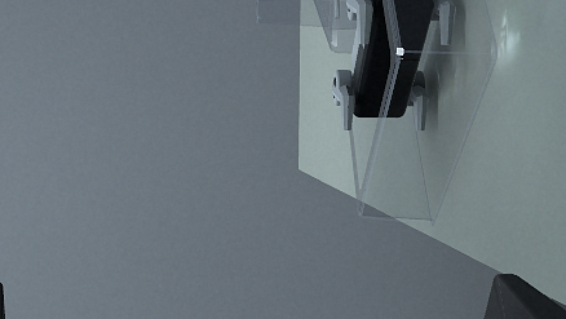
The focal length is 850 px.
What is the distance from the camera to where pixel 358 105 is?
1.901ft

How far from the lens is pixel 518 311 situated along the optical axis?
11.7 centimetres

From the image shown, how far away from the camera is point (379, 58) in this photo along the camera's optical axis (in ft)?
1.782

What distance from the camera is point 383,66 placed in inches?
21.61

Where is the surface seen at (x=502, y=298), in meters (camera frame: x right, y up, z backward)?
(0.031, -0.020, -0.124)

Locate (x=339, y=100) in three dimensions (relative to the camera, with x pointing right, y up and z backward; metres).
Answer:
(0.038, 0.040, -0.578)

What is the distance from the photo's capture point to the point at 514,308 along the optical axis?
11.8 centimetres

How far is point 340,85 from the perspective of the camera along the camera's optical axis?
58.0cm

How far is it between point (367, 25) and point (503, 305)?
0.396m

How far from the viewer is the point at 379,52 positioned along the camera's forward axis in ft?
1.767

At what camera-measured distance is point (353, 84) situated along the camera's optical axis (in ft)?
1.920

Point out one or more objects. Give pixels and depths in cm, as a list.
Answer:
- dog tray (411, 13): 46.7 cm

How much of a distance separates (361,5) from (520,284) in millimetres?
397
